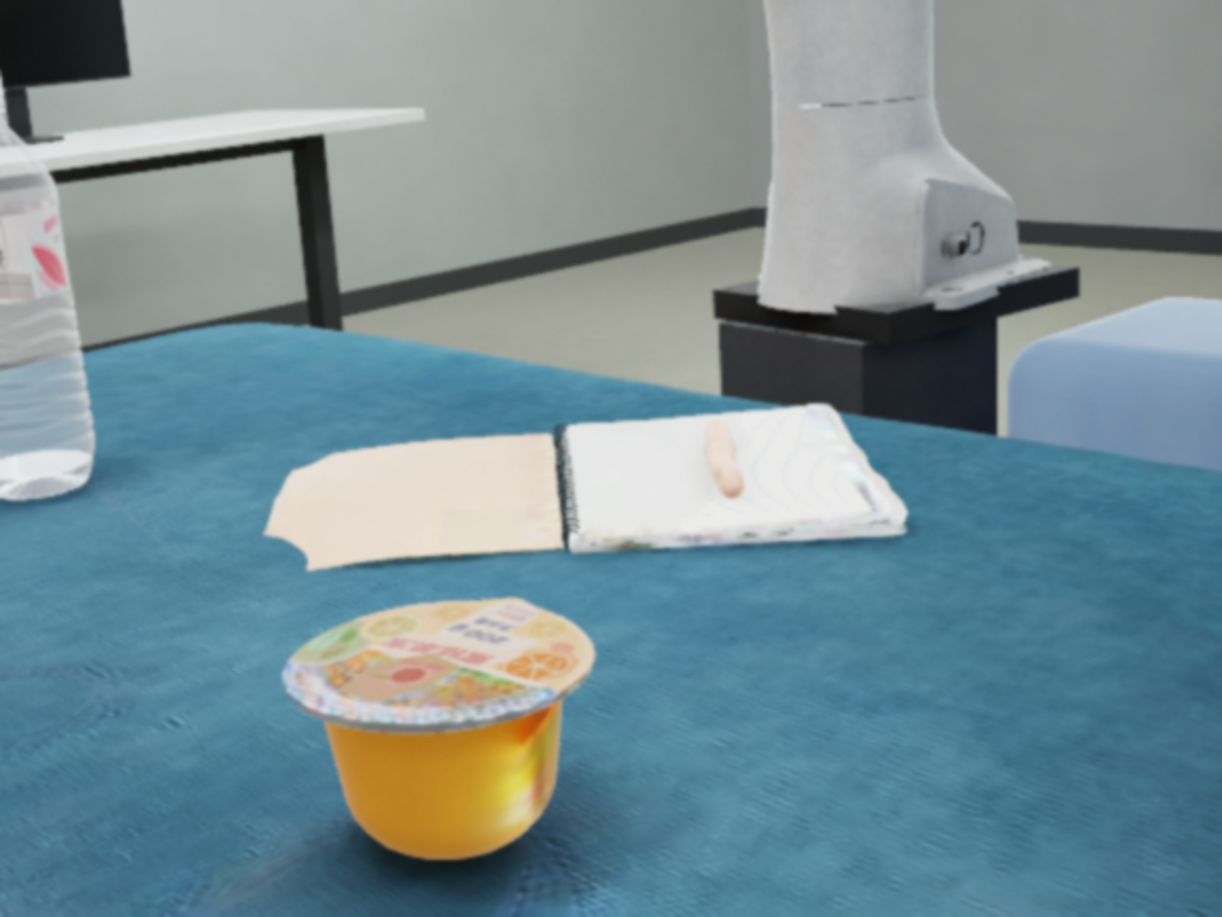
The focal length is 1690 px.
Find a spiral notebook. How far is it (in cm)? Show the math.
Position in the image: (652, 485)
Endpoints: (274, 504), (871, 468)
Size in the image = √((871 - 274)² + (504 - 468)²) = 598 px
Real size ≈ 29.8 cm
Depth = focal length × real size / size in the image = 1690 × 29.8 / 598 = 84.2 cm
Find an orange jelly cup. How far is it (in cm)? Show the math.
Position in the image: (431, 693)
Endpoints: (339, 779), (591, 642)
Size in the image = √((591 - 339)² + (779 - 642)²) = 287 px
Real size ≈ 8.3 cm
Depth = focal length × real size / size in the image = 1690 × 8.3 / 287 = 48.9 cm
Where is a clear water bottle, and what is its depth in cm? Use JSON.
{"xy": [51, 440], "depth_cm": 90.3}
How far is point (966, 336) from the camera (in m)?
1.195
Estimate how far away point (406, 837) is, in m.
0.481
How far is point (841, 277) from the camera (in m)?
1.160
